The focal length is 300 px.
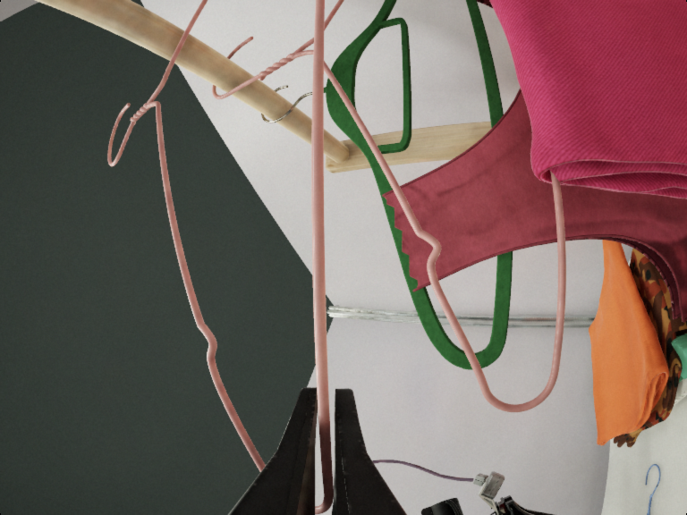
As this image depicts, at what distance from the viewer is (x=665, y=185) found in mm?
69

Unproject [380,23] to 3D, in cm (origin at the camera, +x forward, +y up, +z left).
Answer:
(20.3, 20.7, -3.3)

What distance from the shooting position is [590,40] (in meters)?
0.072

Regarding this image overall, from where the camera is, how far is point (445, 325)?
879mm

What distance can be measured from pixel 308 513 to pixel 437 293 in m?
0.091

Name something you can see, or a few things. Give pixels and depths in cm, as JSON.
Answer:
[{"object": "pink hanger", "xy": [318, 298], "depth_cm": 7.7}, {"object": "orange folded cloth", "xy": [618, 403], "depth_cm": 27.2}]

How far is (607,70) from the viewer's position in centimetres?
7.0

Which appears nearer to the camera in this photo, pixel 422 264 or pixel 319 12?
pixel 319 12

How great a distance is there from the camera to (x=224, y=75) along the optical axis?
0.190 m

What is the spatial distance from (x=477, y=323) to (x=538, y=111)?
84.1 centimetres

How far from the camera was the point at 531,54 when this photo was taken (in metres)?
0.087

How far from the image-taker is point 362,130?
0.437 ft

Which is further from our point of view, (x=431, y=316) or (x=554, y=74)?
(x=431, y=316)

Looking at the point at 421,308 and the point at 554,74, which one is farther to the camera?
the point at 421,308

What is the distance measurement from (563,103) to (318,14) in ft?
0.317

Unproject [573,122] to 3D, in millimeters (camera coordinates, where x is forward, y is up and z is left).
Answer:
(79, 51, -86)

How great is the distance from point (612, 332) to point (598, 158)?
47.0 cm

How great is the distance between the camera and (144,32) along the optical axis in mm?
123
